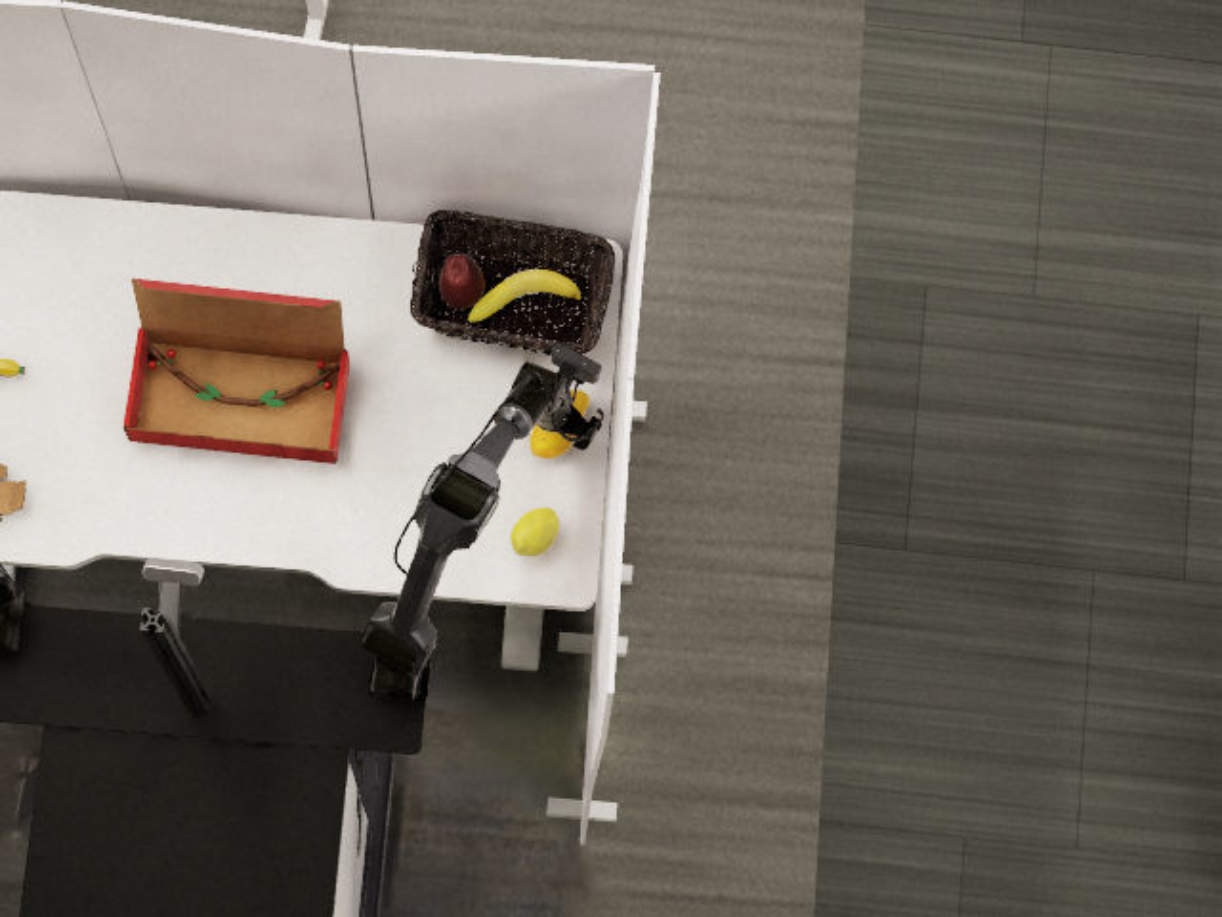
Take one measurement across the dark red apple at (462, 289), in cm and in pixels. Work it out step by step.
Real span: about 8.6 cm
Edges: (462, 254), (462, 309)
Span in pixels = 309 - 254 = 55 px
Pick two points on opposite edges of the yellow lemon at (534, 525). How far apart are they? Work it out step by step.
Real span: about 7.2 cm
Edges: (534, 508), (534, 555)
Span in pixels = 555 - 508 = 47 px
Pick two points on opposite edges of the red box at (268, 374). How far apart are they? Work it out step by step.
Real span: about 32.5 cm
Edges: (134, 360), (347, 383)
Span in pixels = sqrt((347 - 134)^2 + (383 - 360)^2) = 214 px
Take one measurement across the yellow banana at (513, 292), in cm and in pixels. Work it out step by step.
Real span: about 14.4 cm
Edges: (479, 300), (570, 280)
Span in pixels = sqrt((570 - 479)^2 + (300 - 280)^2) = 93 px
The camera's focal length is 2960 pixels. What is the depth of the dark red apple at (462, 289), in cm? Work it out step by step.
Distance from the camera = focal length * real span / span in pixels = 2960 * 8.6 / 55 = 462.8 cm
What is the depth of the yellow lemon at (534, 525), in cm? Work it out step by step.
Distance from the camera = focal length * real span / span in pixels = 2960 * 7.2 / 47 = 453.4 cm
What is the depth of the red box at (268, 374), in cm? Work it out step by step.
Distance from the camera = focal length * real span / span in pixels = 2960 * 32.5 / 214 = 449.5 cm
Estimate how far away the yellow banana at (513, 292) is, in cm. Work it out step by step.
Distance from the camera = focal length * real span / span in pixels = 2960 * 14.4 / 93 = 458.3 cm
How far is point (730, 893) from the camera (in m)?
5.101
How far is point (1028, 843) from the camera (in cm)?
514.2
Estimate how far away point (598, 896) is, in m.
5.093
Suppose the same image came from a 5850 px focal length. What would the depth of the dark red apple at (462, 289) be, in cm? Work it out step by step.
Distance from the camera = focal length * real span / span in pixels = 5850 * 8.6 / 55 = 914.7 cm
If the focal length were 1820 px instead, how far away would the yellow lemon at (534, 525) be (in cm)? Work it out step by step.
Distance from the camera = focal length * real span / span in pixels = 1820 * 7.2 / 47 = 278.8 cm
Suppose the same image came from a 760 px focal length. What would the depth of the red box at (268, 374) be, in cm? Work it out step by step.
Distance from the camera = focal length * real span / span in pixels = 760 * 32.5 / 214 = 115.4 cm
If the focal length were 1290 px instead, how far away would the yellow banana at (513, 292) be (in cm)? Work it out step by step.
Distance from the camera = focal length * real span / span in pixels = 1290 * 14.4 / 93 = 199.7 cm
